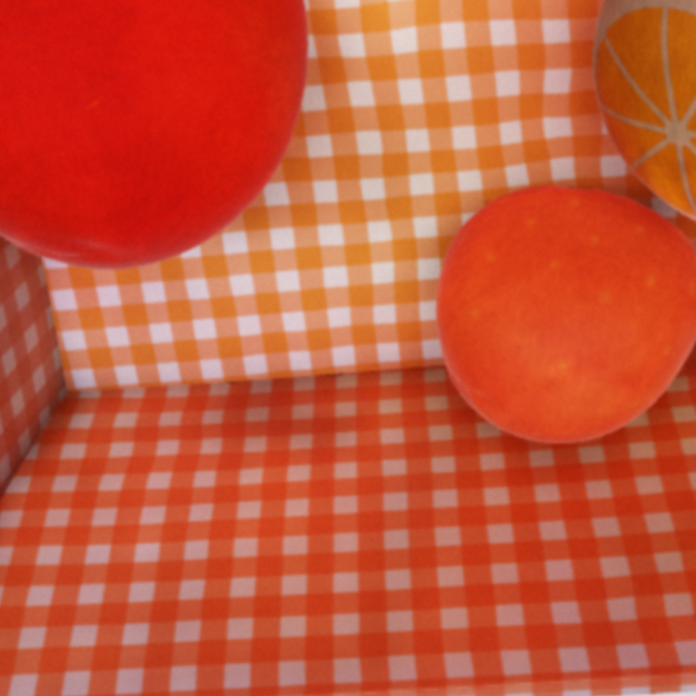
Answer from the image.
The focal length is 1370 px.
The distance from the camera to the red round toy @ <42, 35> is 211 mm.
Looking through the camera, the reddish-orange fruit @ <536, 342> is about 268 mm away.
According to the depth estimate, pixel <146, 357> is 325 mm from the camera.
